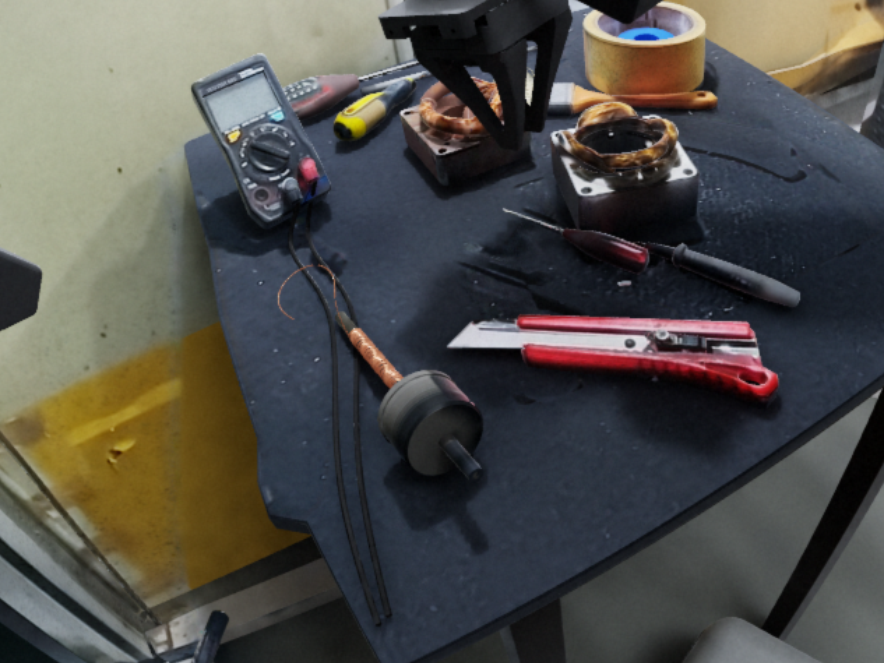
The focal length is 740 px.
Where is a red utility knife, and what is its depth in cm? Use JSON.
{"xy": [672, 358], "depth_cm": 37.6}
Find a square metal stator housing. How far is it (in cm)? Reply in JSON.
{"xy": [634, 176], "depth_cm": 44.3}
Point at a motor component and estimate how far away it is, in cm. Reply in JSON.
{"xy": [437, 425], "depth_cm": 33.5}
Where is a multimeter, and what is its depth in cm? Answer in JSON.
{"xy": [236, 112], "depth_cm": 49.5}
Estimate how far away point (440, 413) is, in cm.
33.3
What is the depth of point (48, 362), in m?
0.712
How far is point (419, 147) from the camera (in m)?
0.540
